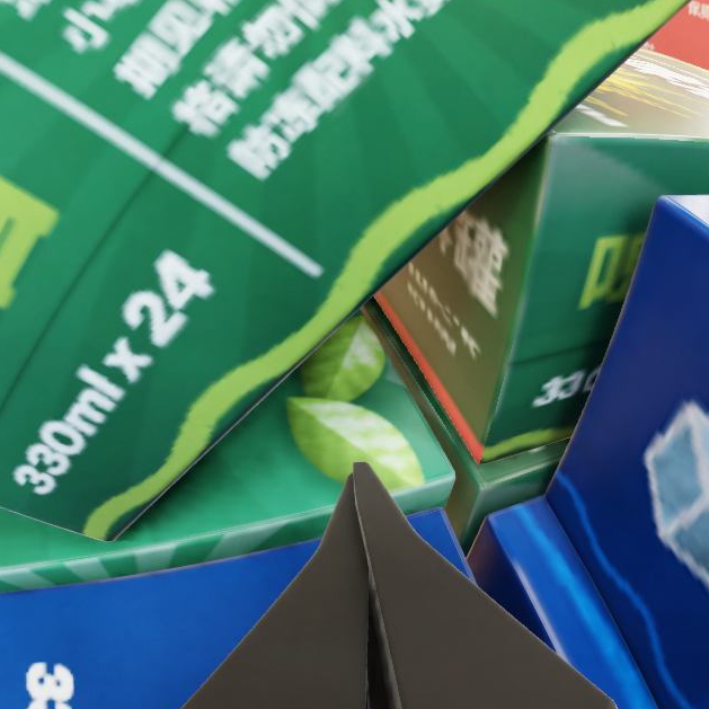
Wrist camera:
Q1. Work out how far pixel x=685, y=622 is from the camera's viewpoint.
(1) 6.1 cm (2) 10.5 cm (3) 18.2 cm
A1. (2) 10.5 cm

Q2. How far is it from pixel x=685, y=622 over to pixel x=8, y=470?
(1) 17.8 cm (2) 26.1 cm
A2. (1) 17.8 cm

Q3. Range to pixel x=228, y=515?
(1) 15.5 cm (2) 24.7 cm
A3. (1) 15.5 cm

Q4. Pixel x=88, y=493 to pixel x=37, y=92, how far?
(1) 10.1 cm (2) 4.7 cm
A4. (1) 10.1 cm

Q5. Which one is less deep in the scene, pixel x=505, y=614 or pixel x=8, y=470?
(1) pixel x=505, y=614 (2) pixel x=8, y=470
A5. (1) pixel x=505, y=614

